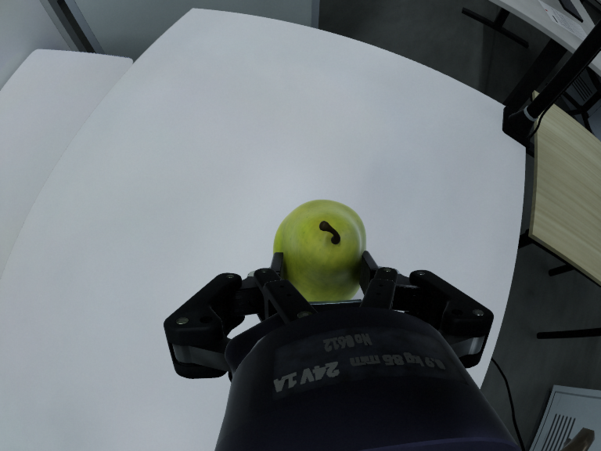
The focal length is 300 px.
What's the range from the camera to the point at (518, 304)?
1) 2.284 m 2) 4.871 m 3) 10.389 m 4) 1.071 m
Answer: 4
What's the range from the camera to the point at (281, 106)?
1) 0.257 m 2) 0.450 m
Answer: 2
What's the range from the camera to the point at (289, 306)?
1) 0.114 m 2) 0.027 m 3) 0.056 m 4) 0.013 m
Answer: 1
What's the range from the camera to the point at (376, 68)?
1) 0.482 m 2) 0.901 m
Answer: 1
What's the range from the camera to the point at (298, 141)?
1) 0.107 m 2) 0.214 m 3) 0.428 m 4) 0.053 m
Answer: 3
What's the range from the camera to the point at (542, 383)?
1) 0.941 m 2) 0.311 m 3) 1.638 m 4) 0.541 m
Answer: 1
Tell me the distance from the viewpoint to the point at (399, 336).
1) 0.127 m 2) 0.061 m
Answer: 2
